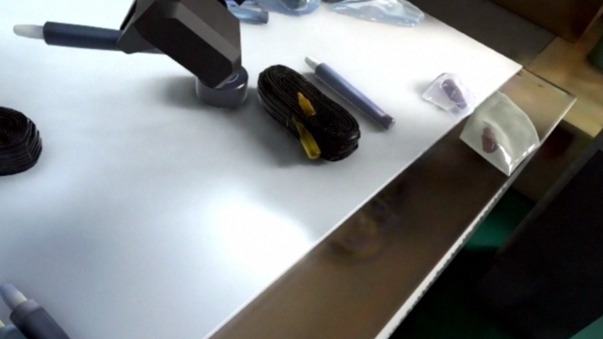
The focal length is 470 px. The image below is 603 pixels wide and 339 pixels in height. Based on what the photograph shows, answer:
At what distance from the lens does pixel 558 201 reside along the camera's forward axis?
57.2cm

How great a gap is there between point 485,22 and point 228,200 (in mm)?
860

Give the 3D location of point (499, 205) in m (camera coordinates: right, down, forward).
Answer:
(0.388, 0.071, 0.910)

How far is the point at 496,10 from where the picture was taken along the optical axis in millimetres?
1067

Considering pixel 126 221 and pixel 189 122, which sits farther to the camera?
pixel 189 122

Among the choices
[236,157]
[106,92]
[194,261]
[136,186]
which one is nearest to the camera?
[194,261]

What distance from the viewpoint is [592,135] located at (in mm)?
800

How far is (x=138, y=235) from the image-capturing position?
340mm

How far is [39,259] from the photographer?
0.315m

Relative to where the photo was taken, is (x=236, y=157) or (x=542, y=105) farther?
(x=542, y=105)

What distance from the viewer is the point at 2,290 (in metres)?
0.285

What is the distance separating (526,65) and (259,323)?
834 millimetres

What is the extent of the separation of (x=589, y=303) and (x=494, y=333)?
0.508 feet

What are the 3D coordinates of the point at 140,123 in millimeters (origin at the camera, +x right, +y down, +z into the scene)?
(-142, -40, 416)

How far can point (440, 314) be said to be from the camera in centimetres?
72.6

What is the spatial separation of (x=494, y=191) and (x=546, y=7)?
0.771m

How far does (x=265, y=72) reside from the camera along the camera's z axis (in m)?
0.440

